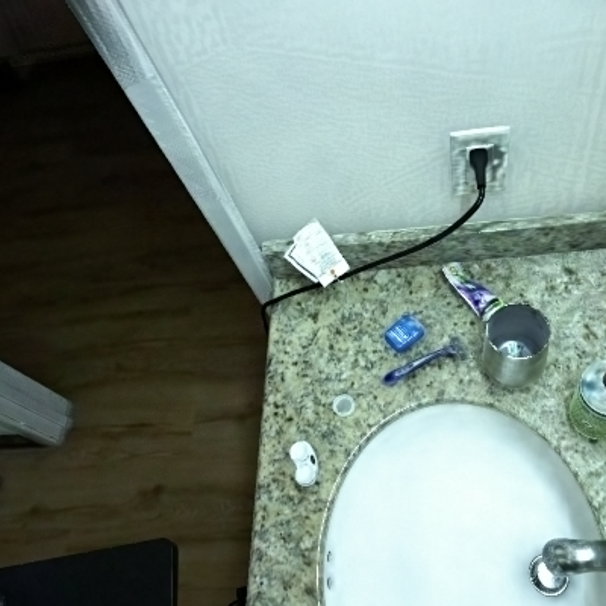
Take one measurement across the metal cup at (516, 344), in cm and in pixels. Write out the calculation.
Real span ≈ 11.6 cm
Endpoints: (510, 387), (522, 303)
Span in the image = √((522 - 510)² + (387 - 303)²) = 85 px
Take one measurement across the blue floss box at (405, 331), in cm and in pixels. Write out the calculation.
Real span ≈ 5.5 cm
Endpoints: (391, 346), (417, 320)
Span in the image = √((417 - 391)² + (346 - 320)²) = 37 px
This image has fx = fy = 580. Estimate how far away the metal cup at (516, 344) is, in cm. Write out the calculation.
Depth = focal length · real span / span in the image = 580 · 11.6 / 85 = 79.2 cm
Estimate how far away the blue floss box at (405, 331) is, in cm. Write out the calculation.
Depth = focal length · real span / span in the image = 580 · 5.5 / 37 = 86.2 cm
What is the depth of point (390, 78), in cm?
63.9
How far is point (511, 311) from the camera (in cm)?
77.2
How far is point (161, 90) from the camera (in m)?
0.637
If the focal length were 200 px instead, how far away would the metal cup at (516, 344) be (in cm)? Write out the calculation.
Depth = focal length · real span / span in the image = 200 · 11.6 / 85 = 27.3 cm
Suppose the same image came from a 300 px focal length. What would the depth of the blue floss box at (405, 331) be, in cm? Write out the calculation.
Depth = focal length · real span / span in the image = 300 · 5.5 / 37 = 44.6 cm
